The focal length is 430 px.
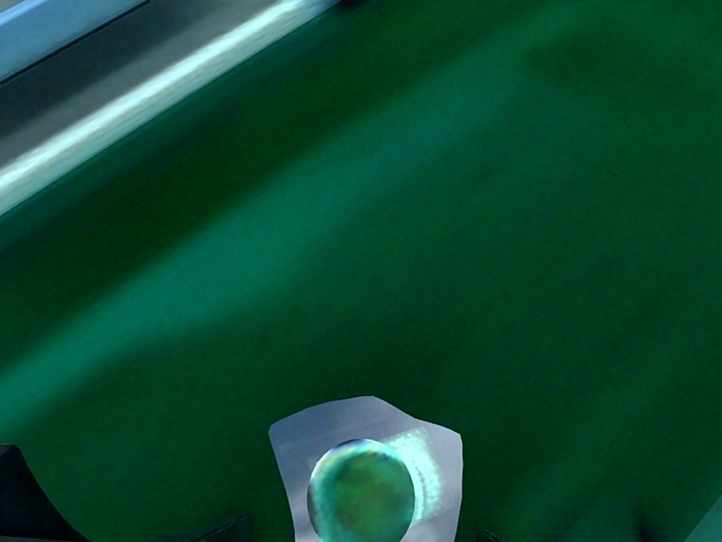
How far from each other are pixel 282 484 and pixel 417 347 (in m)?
0.075

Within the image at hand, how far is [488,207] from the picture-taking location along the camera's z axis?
20.3 centimetres

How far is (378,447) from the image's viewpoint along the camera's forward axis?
0.163 metres

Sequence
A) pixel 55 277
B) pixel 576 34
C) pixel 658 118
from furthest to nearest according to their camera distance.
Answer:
pixel 576 34 → pixel 658 118 → pixel 55 277

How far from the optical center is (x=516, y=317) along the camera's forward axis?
7.25 inches

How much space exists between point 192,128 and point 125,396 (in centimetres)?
13.5

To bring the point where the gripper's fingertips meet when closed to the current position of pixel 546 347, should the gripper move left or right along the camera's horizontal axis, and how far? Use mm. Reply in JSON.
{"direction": "right", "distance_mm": 76}

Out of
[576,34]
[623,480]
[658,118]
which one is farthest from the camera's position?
[576,34]

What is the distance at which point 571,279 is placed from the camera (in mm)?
190

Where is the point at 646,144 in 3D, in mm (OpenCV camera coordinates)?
(143, -63, 214)

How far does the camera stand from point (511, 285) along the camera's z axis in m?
0.189

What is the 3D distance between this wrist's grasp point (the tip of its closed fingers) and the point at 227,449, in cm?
6.1

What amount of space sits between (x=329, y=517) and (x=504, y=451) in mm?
70

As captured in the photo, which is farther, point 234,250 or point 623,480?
point 234,250

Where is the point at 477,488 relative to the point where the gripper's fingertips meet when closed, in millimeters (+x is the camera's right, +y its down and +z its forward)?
(43, -6, 18)

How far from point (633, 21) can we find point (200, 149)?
0.251m

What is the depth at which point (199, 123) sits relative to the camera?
0.226 metres

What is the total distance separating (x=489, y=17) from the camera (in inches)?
9.76

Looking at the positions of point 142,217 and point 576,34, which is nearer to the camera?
point 142,217

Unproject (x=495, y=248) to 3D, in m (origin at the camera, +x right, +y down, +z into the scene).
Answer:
(0.061, -0.010, 0.196)

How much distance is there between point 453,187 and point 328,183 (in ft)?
0.199

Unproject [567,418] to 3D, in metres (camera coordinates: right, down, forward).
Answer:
(0.082, 0.058, 0.169)

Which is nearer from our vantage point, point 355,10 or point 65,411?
point 65,411

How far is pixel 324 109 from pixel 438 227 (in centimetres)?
8.9

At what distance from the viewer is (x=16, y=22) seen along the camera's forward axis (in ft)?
0.699

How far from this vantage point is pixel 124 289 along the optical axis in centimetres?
19.3
